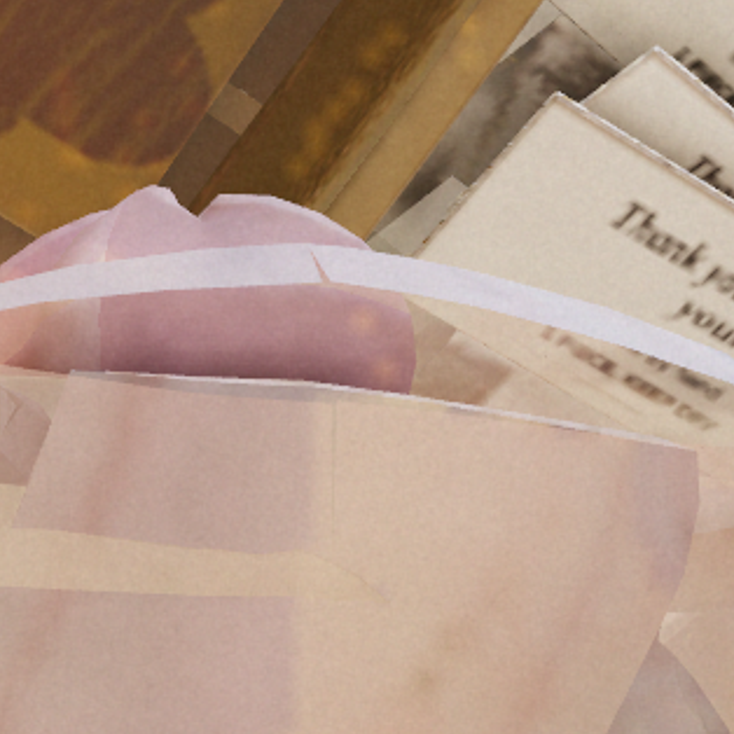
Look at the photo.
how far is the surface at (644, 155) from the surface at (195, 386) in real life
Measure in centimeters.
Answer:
12.6
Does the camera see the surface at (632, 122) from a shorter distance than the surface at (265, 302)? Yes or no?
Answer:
no
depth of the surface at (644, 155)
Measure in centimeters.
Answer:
21.1
